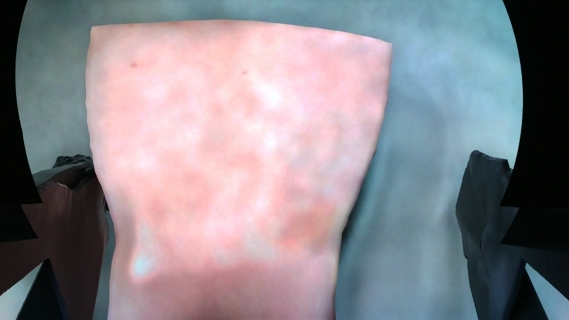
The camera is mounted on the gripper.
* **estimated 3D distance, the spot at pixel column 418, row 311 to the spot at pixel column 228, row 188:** 5.3 centimetres
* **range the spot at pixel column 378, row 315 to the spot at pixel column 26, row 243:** 7.4 centimetres
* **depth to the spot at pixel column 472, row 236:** 10.1 centimetres
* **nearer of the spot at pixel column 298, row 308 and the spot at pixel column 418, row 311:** the spot at pixel column 298, row 308
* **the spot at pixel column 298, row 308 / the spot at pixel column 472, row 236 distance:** 3.5 centimetres
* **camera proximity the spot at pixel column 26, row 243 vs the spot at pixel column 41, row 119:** the spot at pixel column 26, row 243
